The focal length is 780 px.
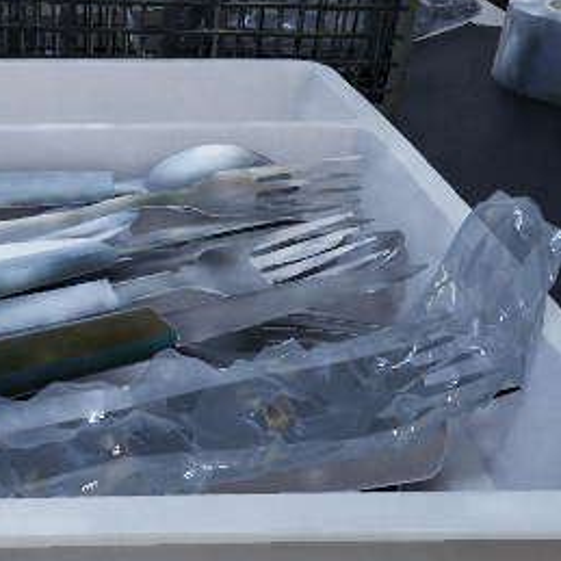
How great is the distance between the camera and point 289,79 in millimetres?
387

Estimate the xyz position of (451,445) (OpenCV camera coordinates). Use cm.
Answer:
(4.3, 4.3, 22.7)

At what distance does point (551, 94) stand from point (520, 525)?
0.408 metres

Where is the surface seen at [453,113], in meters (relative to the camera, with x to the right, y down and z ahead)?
(0.098, -0.100, 0.482)

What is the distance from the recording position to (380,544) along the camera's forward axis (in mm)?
160

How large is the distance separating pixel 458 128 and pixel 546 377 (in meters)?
0.286

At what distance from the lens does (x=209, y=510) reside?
0.138 meters

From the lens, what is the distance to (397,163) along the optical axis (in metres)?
0.281

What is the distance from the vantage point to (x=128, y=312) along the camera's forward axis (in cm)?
20.2

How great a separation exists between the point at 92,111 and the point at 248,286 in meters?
0.180

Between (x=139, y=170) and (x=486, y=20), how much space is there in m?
0.819

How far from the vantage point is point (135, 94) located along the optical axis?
1.224 feet

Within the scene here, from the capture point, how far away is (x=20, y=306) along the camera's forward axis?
203 mm

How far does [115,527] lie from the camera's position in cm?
13.2

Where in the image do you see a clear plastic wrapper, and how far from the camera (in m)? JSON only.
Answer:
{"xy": [499, 282], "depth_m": 0.200}
